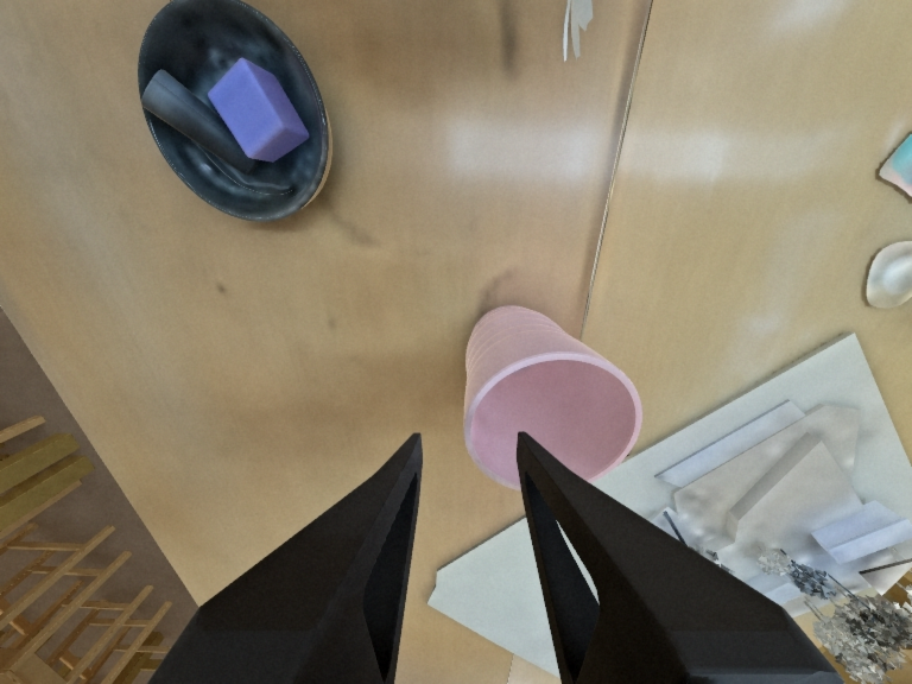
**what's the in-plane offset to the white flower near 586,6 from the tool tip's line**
4 cm right and 16 cm up should do it.

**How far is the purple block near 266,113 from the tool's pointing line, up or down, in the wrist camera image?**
About 13 cm up.

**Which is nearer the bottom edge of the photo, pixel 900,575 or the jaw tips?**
Pixel 900,575 is nearer the bottom of the photo than the jaw tips.

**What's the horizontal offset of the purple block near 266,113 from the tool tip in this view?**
10 cm left or so.

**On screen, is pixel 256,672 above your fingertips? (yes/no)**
No.

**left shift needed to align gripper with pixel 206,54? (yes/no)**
Yes.

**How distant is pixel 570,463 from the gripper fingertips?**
It measures 6 cm.

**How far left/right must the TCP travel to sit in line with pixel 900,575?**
Approximately 38 cm right.

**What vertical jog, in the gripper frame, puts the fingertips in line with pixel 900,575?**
20 cm down in the wrist view.

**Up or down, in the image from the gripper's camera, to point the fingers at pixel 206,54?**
The answer is up.

